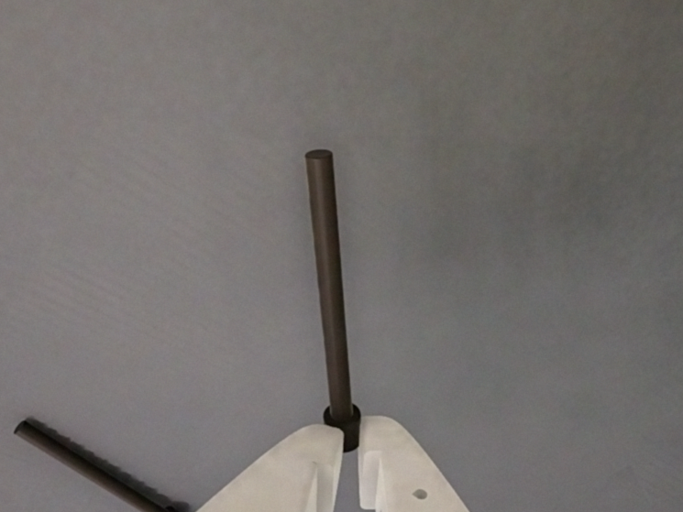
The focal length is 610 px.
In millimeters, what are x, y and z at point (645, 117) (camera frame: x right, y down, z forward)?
(49, -22, 100)

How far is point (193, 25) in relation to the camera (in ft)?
0.274

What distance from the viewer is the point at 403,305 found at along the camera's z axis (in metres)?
0.112

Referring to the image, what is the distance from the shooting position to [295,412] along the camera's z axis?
0.121m

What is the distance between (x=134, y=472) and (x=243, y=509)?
2.74 inches

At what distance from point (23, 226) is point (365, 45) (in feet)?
0.193

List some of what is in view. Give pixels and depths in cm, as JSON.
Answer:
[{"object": "black screw", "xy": [320, 160], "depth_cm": 6.3}]

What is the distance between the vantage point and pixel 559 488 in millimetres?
147

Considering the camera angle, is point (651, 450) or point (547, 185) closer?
point (547, 185)

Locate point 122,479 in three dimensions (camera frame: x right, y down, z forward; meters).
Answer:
(-0.045, 0.046, 0.124)

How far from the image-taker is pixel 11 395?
0.358ft

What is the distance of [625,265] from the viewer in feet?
0.377

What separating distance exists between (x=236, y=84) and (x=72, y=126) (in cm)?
2.4

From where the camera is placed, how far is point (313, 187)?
0.064 m

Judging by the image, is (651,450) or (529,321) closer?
(529,321)

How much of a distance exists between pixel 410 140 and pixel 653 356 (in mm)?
75

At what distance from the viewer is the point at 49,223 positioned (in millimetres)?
94
